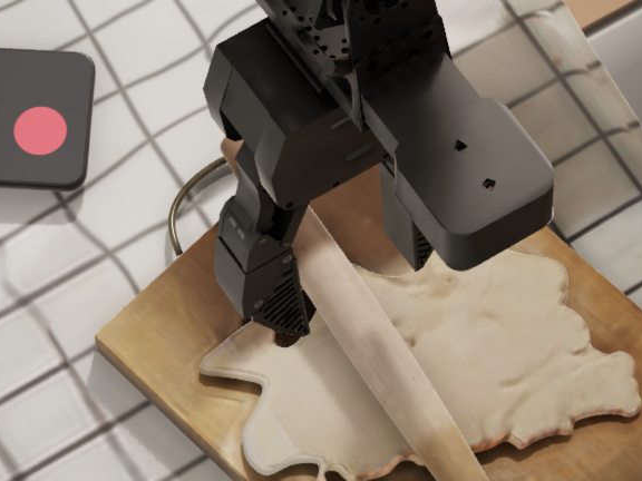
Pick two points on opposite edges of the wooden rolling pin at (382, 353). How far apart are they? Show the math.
Real size ≈ 2.5 cm
Edge pixels: (357, 370), (402, 340)
Apparent size = sqrt((402 - 357)^2 + (370 - 340)^2) = 54 px
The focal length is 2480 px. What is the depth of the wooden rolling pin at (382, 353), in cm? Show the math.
Distance = focal length * real size / apparent size = 2480 * 2.5 / 54 = 114.8 cm
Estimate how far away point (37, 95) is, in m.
1.248
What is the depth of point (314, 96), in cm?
97.6
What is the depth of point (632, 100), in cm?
171.1
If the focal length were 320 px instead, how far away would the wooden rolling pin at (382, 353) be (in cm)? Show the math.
Distance = focal length * real size / apparent size = 320 * 2.5 / 54 = 14.8 cm
